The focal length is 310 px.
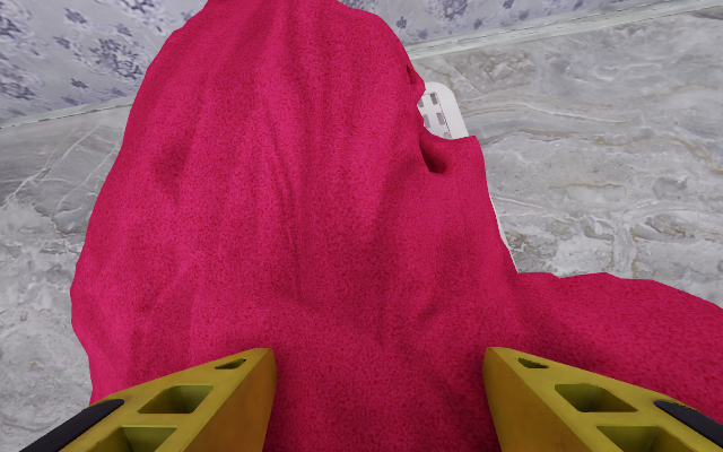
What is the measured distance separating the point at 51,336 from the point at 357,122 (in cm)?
34.5

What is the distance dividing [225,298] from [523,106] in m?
0.329

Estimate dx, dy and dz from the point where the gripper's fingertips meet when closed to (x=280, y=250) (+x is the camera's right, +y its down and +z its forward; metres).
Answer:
(-0.030, -0.033, 0.003)

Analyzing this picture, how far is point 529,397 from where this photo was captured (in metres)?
0.065

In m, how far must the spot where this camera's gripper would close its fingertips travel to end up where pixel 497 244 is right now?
0.074

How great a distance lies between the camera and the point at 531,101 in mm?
310

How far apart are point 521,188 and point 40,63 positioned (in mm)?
473

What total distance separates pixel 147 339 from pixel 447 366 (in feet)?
0.318

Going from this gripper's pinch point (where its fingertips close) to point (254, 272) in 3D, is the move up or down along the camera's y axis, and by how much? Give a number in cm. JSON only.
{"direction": "up", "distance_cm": 2.6}

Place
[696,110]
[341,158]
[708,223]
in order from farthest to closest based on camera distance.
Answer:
[696,110]
[708,223]
[341,158]

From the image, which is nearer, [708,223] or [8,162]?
[708,223]

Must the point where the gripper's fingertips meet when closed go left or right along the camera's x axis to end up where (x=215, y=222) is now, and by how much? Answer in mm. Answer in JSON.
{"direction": "left", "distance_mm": 52}

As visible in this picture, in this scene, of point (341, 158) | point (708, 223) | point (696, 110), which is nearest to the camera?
point (341, 158)

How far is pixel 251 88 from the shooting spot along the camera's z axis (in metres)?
0.104

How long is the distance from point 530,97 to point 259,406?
353mm

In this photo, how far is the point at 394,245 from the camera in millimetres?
89

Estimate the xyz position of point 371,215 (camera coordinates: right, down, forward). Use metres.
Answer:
(0.003, -0.003, 0.088)

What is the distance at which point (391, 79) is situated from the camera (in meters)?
0.109

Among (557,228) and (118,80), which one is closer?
(557,228)

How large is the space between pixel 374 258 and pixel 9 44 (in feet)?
1.326

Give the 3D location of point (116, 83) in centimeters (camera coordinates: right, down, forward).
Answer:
(-26.4, -15.4, 33.0)

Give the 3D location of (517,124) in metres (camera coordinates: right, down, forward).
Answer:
(0.155, -0.100, 0.304)

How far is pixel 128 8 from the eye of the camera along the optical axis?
263 millimetres

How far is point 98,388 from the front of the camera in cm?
11.7

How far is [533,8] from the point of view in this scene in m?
0.340

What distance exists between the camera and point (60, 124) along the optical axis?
0.328 meters

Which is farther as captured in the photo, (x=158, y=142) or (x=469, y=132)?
(x=469, y=132)
